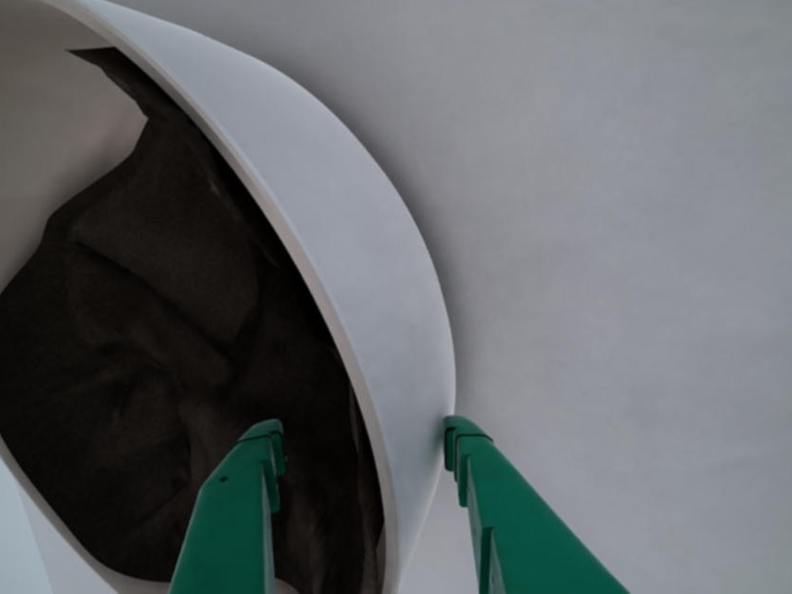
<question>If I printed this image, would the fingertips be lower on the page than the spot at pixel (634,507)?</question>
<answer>no</answer>
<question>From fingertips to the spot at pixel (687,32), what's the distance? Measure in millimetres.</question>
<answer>107</answer>
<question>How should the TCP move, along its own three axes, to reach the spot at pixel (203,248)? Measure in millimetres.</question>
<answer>left: 71 / up: 24 / forward: 74</answer>
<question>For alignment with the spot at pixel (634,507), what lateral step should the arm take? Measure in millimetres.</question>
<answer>right: 70</answer>
